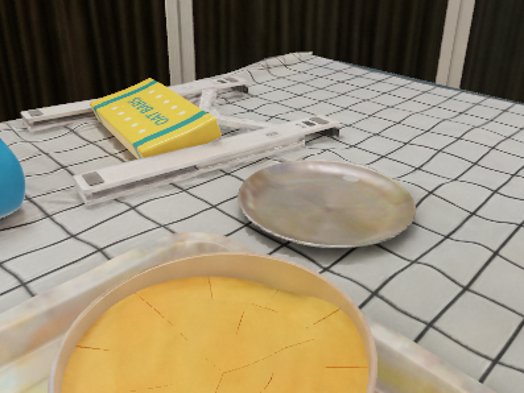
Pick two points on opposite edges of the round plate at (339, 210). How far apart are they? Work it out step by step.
Physical size ≈ 13.8 cm
Edge pixels: (238, 203), (414, 203)
Size in the image = 414 - 238 = 176 px
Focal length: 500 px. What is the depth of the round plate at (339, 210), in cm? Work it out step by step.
Depth = focal length · physical size / size in the image = 500 · 13.8 / 176 = 39.2 cm
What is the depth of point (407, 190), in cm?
40.9
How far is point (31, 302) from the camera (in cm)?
25.7
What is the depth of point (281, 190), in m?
0.417
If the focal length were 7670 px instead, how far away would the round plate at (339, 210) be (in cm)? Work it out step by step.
Depth = focal length · physical size / size in the image = 7670 · 13.8 / 176 = 601.4 cm
